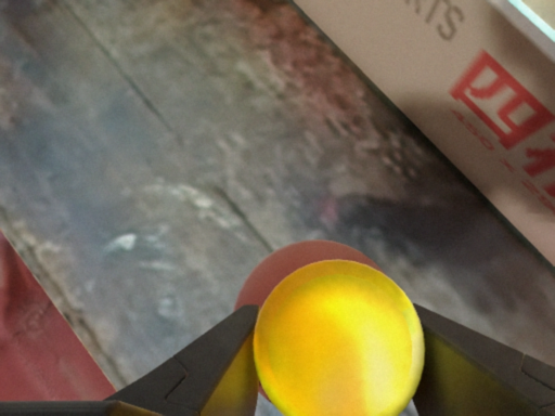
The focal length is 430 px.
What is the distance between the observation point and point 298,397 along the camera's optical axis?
83 millimetres

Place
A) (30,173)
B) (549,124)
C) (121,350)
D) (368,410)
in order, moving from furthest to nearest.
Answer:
1. (30,173)
2. (121,350)
3. (549,124)
4. (368,410)

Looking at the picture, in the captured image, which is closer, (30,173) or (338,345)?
(338,345)

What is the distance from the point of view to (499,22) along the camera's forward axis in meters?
0.171

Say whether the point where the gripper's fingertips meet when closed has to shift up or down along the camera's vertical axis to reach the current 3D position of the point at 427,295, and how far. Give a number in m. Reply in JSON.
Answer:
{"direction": "down", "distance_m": 0.024}

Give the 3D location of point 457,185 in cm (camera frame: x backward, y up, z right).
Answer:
(-27.5, 1.4, 11.5)

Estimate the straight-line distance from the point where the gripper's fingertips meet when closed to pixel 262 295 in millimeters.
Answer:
20

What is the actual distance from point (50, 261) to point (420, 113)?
24.8 cm

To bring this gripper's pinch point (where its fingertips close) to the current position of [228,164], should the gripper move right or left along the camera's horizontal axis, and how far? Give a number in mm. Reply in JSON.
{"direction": "left", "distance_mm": 43}

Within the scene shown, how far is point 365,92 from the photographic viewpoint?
11.37 inches

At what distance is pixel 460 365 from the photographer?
0.074 metres

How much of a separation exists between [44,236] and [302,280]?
0.795 ft

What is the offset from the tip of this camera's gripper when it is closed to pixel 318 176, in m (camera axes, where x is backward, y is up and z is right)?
(-0.170, 0.050, 0.015)

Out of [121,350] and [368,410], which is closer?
[368,410]

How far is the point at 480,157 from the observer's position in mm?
245

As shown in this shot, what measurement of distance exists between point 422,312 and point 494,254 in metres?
0.198

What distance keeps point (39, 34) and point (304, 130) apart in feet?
0.648

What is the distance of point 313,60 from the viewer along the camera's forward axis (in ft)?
0.965

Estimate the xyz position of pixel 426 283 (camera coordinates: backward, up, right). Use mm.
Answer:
(-263, -46, 91)

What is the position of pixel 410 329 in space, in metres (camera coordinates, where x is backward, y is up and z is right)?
(-0.085, -0.024, 0.026)

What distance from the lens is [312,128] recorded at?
284 millimetres

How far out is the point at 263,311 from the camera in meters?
0.086

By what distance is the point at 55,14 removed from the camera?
12.00 inches

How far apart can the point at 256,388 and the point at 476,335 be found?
4.6cm

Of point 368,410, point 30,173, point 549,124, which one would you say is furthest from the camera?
point 30,173

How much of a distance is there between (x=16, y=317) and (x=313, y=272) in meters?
1.178
